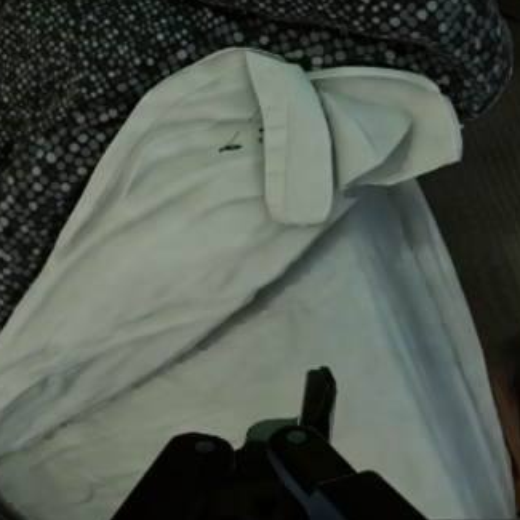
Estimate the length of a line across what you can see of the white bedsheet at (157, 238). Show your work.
Actual size ≈ 17.3 cm
Edges: (101, 158), (217, 325)
Apparent size = √((217 − 101)² + (325 − 158)²) = 203 px
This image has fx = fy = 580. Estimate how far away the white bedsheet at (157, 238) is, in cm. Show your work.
Depth = focal length × actual size ÷ apparent size = 580 × 17.3 ÷ 203 = 49.4 cm
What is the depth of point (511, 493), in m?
0.71
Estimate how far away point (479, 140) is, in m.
1.13
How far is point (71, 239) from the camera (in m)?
0.47
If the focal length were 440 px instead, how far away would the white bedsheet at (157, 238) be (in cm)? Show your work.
Depth = focal length × actual size ÷ apparent size = 440 × 17.3 ÷ 203 = 37.5 cm
